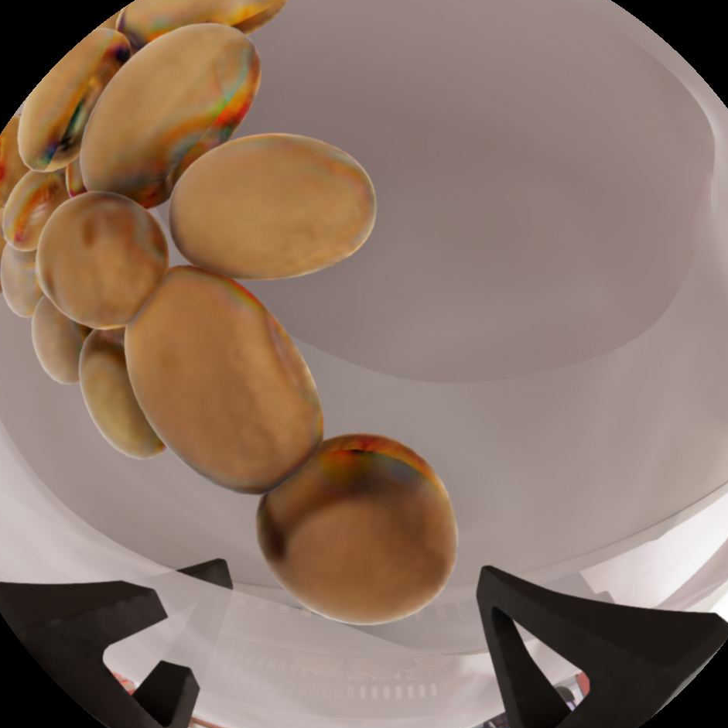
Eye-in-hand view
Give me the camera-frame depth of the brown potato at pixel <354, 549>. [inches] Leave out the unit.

2.8

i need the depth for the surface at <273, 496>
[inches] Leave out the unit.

3.3

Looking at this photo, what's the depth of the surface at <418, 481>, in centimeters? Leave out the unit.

8.4

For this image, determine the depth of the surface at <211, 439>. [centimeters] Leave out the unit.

7.2

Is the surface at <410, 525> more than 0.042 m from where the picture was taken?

Yes.

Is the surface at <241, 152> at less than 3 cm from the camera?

No.

